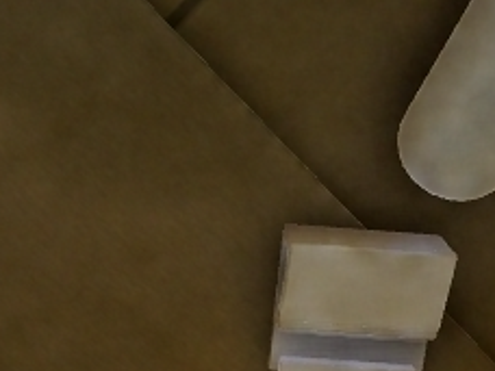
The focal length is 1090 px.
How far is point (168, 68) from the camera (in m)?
0.28
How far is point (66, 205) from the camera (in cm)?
29.4
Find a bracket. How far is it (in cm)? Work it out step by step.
Pixel: (376, 309)
Endpoints: (275, 299), (442, 312)
Size in the image = √((442 − 275)² + (312 − 299)²) = 168 px
Physical size ≈ 4.4 cm
Distance from the camera = focal length × physical size ÷ size in the image = 1090 × 4.4 ÷ 168 = 28.5 cm
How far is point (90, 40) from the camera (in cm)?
27.8
